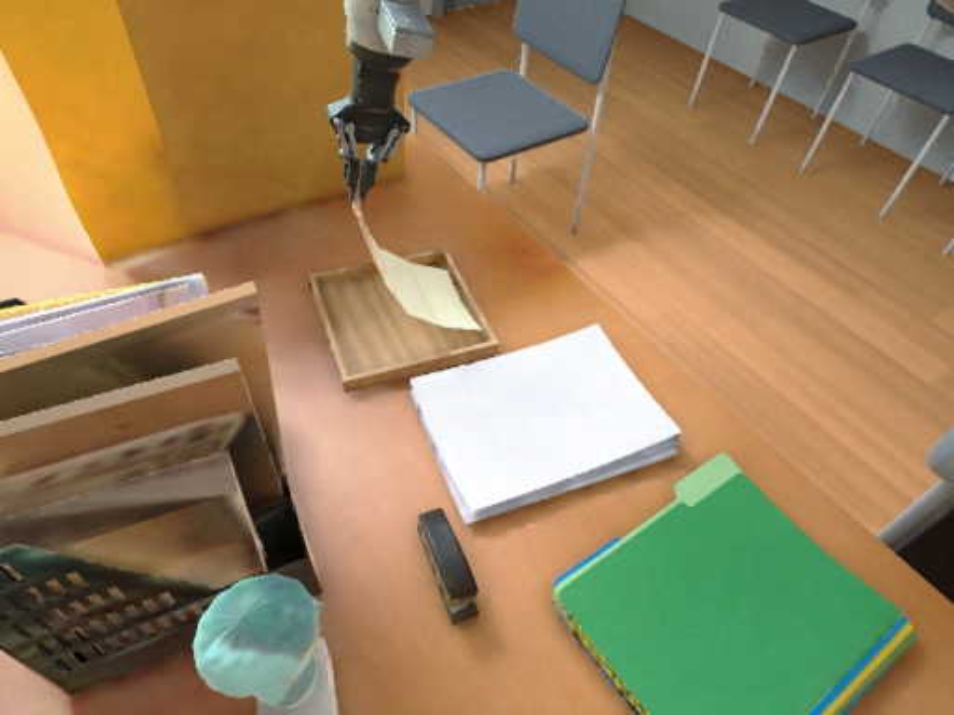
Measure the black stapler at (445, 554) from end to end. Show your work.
Actual size ≈ 12.5 cm
Endpoints: (430, 510), (469, 620)
Size in the image = √((469 - 430)² + (620 - 510)²) = 117 px
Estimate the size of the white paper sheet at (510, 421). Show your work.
Actual size ≈ 29.8 cm
Endpoints: (438, 447), (635, 376)
Size in the image = √((635 - 438)² + (447 - 376)²) = 209 px
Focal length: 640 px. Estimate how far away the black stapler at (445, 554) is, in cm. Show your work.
Depth = focal length × actual size / size in the image = 640 × 12.5 / 117 = 68.4 cm
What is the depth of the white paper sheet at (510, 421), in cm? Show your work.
Depth = focal length × actual size / size in the image = 640 × 29.8 / 209 = 91.3 cm
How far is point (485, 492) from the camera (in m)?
0.769
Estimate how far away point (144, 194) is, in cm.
99.6
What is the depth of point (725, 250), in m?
2.418
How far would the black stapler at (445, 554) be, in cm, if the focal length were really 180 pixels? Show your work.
Depth = focal length × actual size / size in the image = 180 × 12.5 / 117 = 19.2 cm
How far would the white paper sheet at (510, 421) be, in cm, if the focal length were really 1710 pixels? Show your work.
Depth = focal length × actual size / size in the image = 1710 × 29.8 / 209 = 243.8 cm
